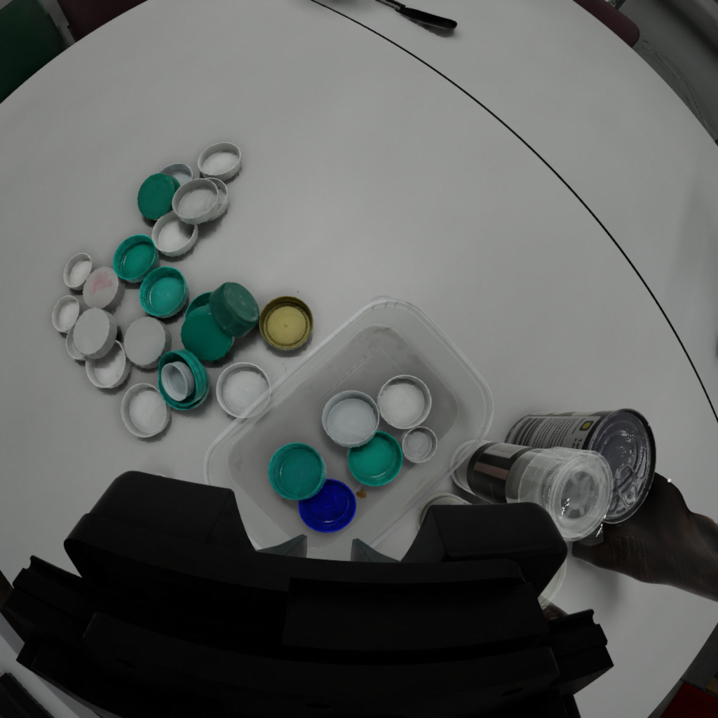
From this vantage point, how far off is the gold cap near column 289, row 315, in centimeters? 27.2 cm
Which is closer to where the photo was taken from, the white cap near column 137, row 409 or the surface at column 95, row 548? The surface at column 95, row 548
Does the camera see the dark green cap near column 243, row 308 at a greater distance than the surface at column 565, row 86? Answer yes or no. No
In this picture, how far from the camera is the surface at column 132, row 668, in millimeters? 23 mm
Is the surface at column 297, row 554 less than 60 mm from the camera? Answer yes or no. No
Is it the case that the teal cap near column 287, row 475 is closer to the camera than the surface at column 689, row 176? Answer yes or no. Yes
